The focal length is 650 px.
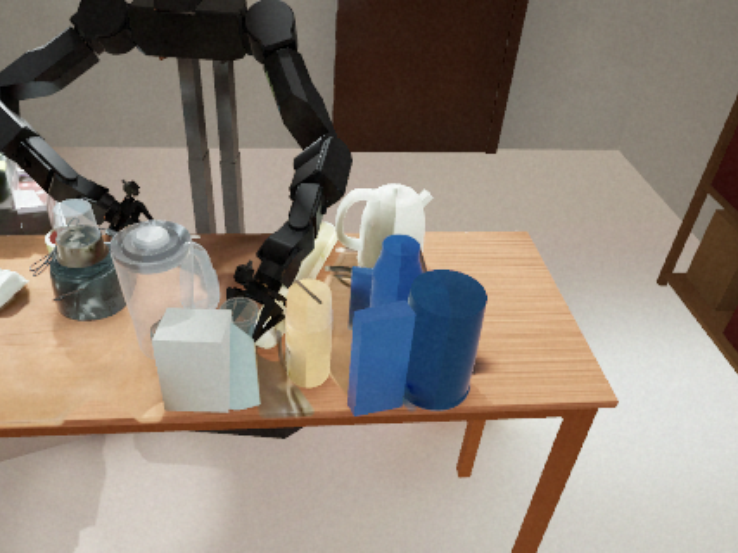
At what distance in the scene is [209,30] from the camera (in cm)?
151.9

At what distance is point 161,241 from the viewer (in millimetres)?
1126

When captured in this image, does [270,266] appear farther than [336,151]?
No

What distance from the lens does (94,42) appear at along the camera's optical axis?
59.73 inches

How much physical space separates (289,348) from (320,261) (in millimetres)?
339

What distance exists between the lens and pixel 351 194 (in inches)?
55.58

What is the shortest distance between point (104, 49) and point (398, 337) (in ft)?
3.499

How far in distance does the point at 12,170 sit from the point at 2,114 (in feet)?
0.896

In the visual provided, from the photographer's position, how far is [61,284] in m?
1.273

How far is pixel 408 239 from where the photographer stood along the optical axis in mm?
1182

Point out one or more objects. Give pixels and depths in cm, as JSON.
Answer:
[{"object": "light grey box", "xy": [189, 332], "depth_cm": 107.9}, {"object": "blue carton", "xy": [384, 370], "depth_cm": 113.4}, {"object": "white jug", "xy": [382, 220], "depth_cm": 141.7}]

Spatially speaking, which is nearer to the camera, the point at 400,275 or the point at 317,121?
the point at 400,275

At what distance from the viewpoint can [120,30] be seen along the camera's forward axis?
151.4cm

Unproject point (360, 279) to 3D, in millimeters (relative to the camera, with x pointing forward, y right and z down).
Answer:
(1215, -16, 5)

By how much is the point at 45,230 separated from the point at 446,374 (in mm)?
1203

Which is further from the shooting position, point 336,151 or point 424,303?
point 336,151

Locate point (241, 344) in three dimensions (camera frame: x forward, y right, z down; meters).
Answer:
(1.148, -0.227, 0.121)

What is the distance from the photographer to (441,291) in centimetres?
112.6
